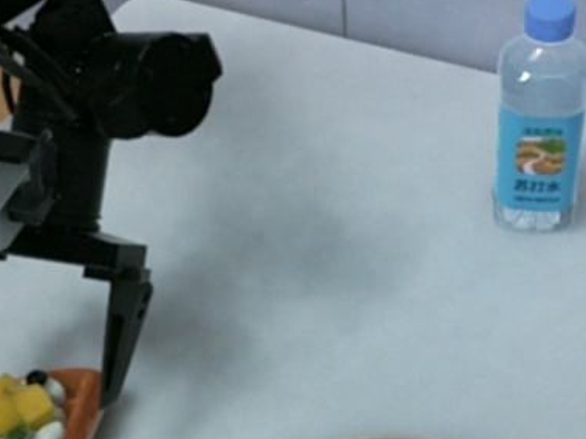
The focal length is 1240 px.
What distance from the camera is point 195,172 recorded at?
928 mm

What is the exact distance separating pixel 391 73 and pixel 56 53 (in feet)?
1.249

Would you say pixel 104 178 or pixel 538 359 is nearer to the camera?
pixel 104 178

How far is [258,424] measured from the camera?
2.477 feet

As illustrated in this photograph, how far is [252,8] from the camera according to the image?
109.0 centimetres

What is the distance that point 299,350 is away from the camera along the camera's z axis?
795 mm

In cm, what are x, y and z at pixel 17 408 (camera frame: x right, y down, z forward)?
(-15.6, 10.7, 70.3)

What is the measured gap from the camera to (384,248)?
85.8 cm

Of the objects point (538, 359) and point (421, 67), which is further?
point (421, 67)

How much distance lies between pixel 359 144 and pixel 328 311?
17.1cm

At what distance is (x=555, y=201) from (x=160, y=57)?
32.1 centimetres

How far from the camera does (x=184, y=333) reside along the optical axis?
31.96 inches

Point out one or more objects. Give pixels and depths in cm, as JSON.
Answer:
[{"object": "triangular pastry", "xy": [25, 413], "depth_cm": 70.4}, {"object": "clear water bottle", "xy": [557, 99], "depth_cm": 77.0}]

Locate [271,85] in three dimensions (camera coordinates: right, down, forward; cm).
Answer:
(-1.8, -10.8, 100.0)

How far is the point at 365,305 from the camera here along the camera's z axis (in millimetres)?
820

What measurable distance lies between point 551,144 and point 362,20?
0.943 feet

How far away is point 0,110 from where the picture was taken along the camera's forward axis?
6.993 feet
